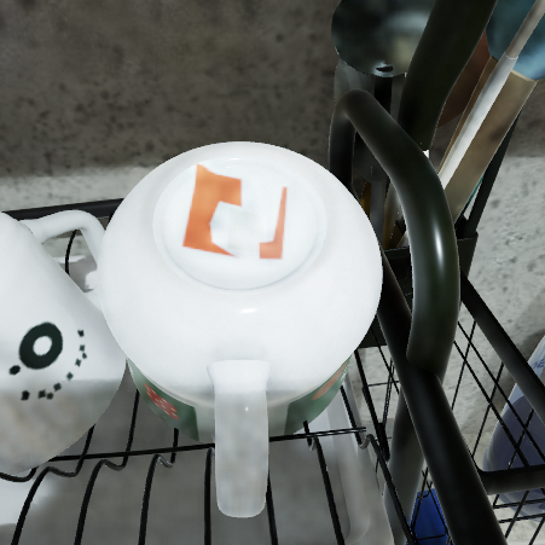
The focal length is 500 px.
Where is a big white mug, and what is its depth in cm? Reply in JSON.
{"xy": [250, 273], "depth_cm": 17.5}
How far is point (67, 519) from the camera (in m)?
0.24
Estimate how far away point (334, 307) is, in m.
0.17
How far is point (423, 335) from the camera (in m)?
0.18
